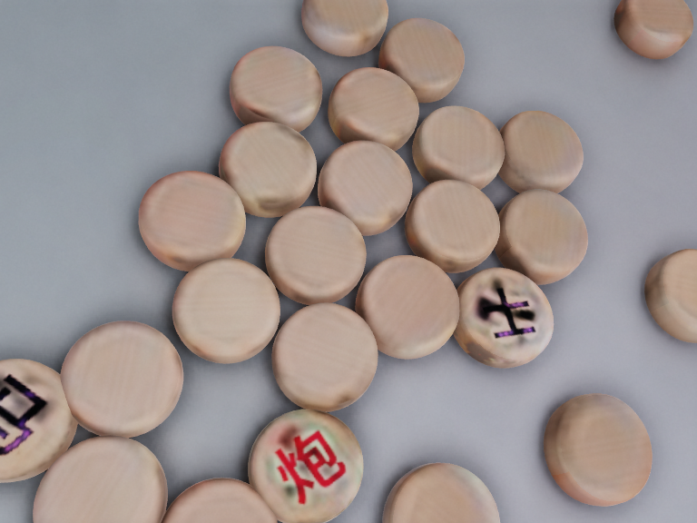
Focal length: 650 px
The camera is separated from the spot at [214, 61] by 20 cm.
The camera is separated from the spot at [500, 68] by 22 cm.
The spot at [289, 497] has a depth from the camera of 15 cm.
